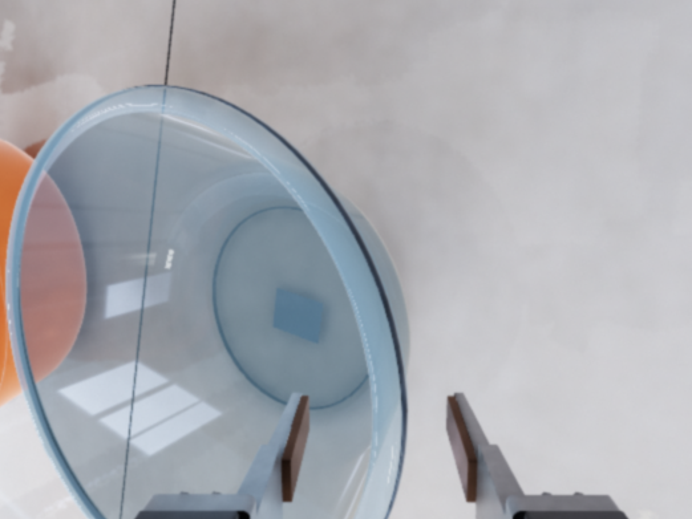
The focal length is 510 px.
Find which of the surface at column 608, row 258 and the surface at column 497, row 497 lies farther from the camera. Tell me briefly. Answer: the surface at column 608, row 258
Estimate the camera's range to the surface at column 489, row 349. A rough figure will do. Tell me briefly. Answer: Looks like 0.27 metres.
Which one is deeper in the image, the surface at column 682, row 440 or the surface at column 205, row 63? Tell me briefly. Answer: the surface at column 205, row 63
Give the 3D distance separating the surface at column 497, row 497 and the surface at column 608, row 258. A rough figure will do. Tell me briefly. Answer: It comes to 0.15 metres.
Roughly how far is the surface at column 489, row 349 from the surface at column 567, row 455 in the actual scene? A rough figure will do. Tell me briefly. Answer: About 0.07 metres, straight-line.
